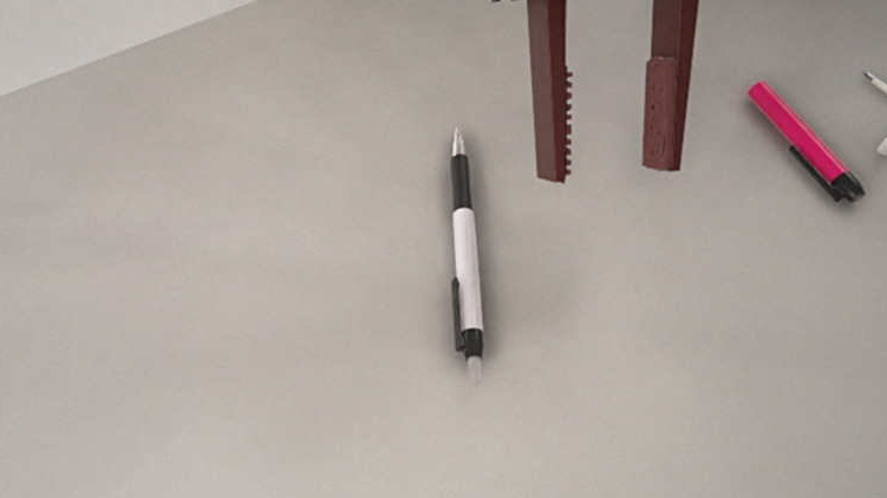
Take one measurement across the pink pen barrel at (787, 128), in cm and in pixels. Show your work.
Real span ≈ 8.0 cm
Opposite edges: (750, 88), (856, 200)
Apparent span = √((856 - 750)² + (200 - 88)²) = 154 px
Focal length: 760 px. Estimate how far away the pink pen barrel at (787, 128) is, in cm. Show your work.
Depth = focal length · real span / apparent span = 760 · 8.0 / 154 = 39.5 cm
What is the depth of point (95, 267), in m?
0.37
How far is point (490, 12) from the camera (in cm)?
44.6
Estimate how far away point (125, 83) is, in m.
0.43
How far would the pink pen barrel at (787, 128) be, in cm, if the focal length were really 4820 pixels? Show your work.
Depth = focal length · real span / apparent span = 4820 · 8.0 / 154 = 250.4 cm
